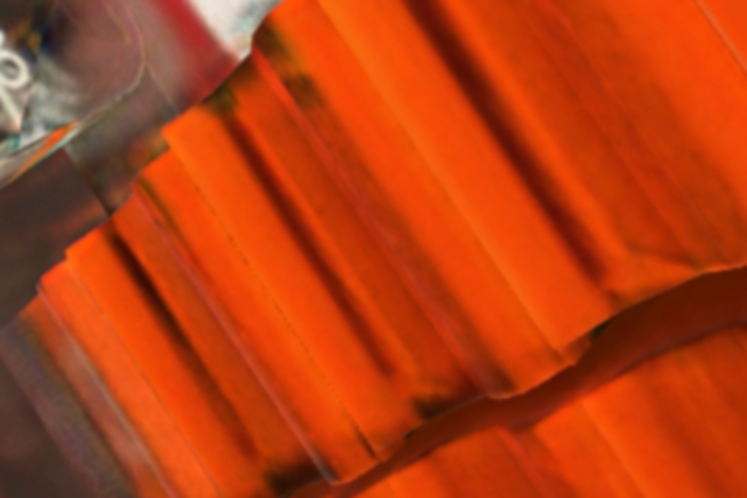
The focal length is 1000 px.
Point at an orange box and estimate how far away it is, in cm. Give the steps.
Location: (293, 123)
Edge pixels: (218, 85), (507, 398)
Apparent size = √((507 - 218)² + (398 - 85)²) = 426 px
Physical size ≈ 7.2 cm
Distance = focal length × physical size / apparent size = 1000 × 7.2 / 426 = 16.9 cm
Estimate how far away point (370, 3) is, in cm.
14.8
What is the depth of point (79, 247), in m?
0.209
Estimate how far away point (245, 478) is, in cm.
20.5
